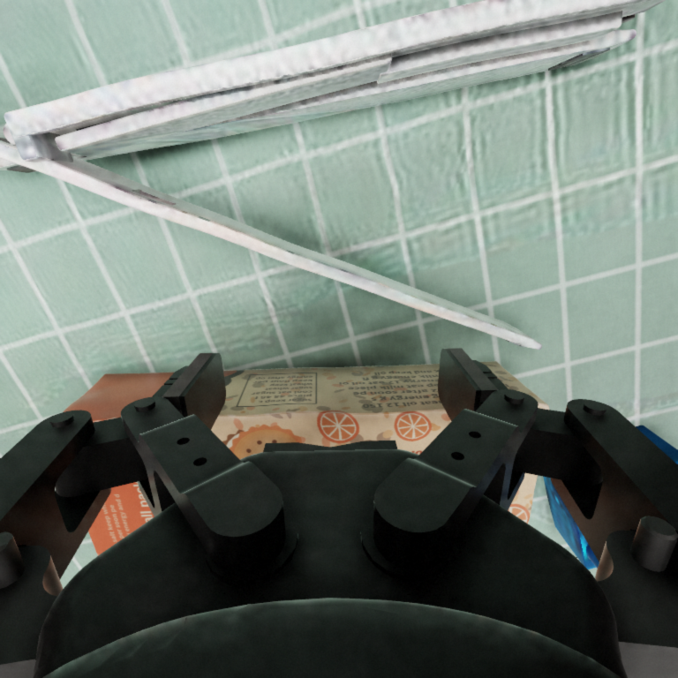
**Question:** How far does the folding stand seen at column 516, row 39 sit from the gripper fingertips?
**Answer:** Roughly 0.133m

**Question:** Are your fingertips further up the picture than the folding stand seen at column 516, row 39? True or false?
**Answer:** False

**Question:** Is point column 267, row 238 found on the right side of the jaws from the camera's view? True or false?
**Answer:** False

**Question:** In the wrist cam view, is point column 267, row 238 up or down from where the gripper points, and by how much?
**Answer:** Up: 0.049m

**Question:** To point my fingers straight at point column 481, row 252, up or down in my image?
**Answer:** Up

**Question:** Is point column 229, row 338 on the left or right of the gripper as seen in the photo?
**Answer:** Left

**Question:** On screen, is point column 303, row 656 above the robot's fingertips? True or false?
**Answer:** False

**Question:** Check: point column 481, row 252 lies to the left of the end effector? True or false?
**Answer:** False

